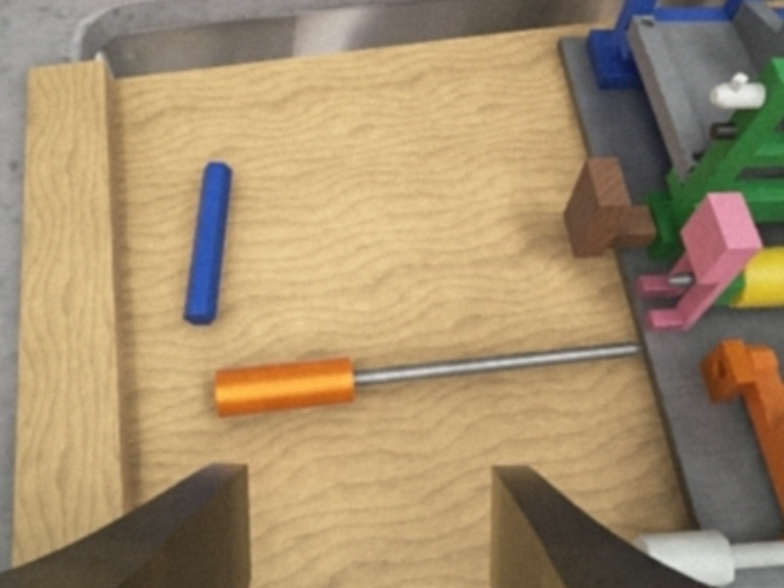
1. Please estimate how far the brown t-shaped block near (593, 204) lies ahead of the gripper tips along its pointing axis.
16.1 cm
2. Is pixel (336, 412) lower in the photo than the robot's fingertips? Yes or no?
no
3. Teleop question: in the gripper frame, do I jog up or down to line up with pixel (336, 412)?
down
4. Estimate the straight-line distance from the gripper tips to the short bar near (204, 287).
17.9 cm
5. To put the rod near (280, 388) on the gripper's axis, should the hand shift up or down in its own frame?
down
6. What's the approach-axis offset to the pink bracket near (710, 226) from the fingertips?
13.2 cm
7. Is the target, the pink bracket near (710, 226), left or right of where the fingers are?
right
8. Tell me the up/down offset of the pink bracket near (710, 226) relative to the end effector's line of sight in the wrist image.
up 3.4 cm
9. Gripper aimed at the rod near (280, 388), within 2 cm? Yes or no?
no
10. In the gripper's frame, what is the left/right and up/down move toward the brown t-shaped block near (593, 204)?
right 7.7 cm, up 3.9 cm
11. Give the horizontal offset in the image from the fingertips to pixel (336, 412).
left 1.9 cm
